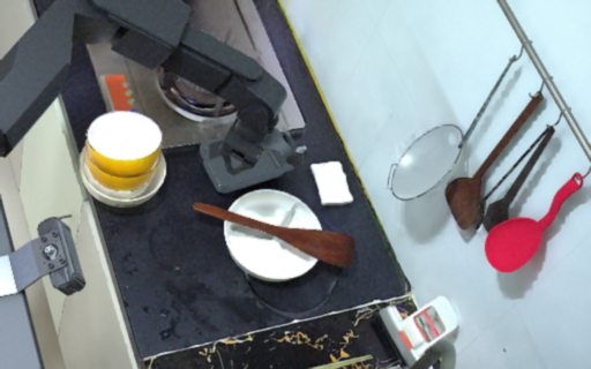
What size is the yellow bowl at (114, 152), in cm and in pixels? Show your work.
Actual span ≈ 13.0 cm
Edges: (87, 144), (161, 144)
Span in the image = 161 − 87 = 74 px
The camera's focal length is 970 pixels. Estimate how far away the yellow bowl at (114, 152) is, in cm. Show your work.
Depth = focal length × actual span / span in the image = 970 × 13.0 / 74 = 170.4 cm
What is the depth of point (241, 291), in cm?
179.5
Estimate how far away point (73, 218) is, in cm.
196.5
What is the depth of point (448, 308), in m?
1.762
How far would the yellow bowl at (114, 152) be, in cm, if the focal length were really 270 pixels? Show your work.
Depth = focal length × actual span / span in the image = 270 × 13.0 / 74 = 47.4 cm
